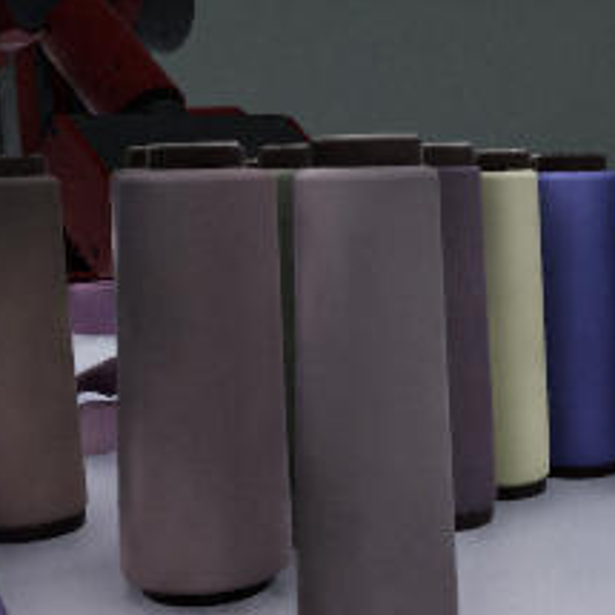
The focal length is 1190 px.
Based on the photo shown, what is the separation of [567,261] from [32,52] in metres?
1.251

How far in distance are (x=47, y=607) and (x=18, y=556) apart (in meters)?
0.051

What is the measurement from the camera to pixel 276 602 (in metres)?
0.337

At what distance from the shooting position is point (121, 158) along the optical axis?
605 mm

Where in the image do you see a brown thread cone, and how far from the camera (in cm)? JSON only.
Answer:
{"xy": [10, 278], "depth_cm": 39.3}

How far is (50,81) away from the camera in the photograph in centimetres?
157.4

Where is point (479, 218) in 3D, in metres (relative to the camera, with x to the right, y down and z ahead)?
(0.055, -0.029, 0.382)

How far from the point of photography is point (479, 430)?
1.264 ft

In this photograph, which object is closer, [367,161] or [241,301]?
[367,161]

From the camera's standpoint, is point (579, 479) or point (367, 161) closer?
point (367, 161)

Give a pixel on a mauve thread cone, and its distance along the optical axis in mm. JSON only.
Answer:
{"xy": [193, 542], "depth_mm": 328}

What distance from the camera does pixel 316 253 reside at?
10.65 inches

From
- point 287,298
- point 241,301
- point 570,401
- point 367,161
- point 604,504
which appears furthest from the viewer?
point 570,401

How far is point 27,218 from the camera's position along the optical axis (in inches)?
15.50

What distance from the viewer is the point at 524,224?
409mm

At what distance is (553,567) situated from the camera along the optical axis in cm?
35.0

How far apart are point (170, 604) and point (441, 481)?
0.101 metres

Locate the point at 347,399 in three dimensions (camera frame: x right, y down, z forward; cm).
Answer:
(0.9, 2.1, 26.9)

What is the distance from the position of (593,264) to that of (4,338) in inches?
8.09
